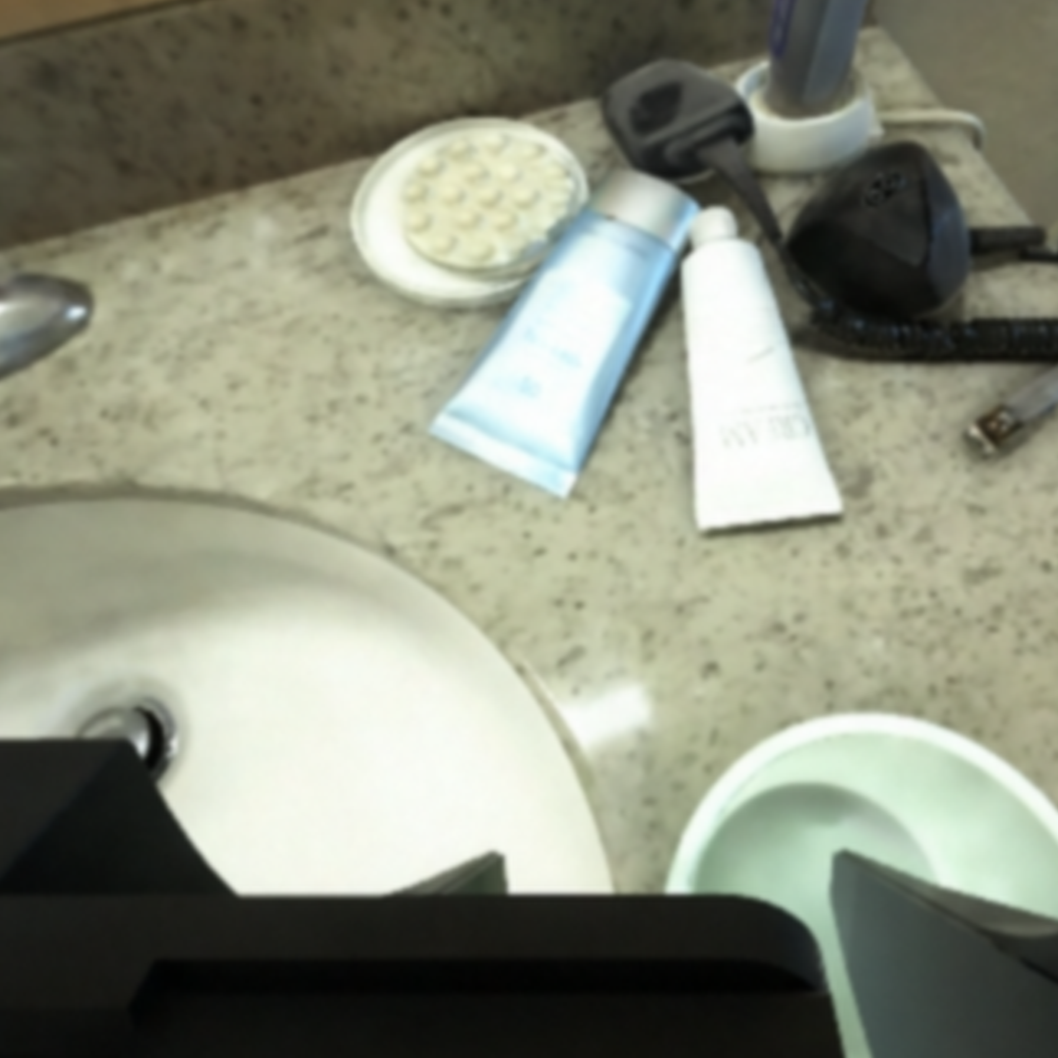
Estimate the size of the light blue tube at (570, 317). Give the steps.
Physical size ≈ 9.5 cm
Opposite edges: (497, 464), (618, 223)
Apparent size = √((618 − 497)² + (464 − 223)²) = 270 px
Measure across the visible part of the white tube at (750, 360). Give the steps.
Physical size ≈ 9.5 cm
Opposite edges: (736, 239), (769, 520)
Apparent size = √((769 − 736)² + (520 − 239)²) = 283 px
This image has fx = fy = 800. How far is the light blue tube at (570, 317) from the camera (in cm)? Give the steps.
Distance from the camera = focal length × physical size ÷ apparent size = 800 × 9.5 ÷ 270 = 28.1 cm
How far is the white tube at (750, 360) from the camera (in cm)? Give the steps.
Distance from the camera = focal length × physical size ÷ apparent size = 800 × 9.5 ÷ 283 = 26.9 cm
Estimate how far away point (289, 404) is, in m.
0.282
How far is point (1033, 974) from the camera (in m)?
0.072
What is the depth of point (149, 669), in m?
0.382
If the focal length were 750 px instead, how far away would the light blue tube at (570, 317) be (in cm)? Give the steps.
Distance from the camera = focal length × physical size ÷ apparent size = 750 × 9.5 ÷ 270 = 26.4 cm
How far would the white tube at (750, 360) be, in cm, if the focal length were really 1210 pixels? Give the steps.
Distance from the camera = focal length × physical size ÷ apparent size = 1210 × 9.5 ÷ 283 = 40.6 cm
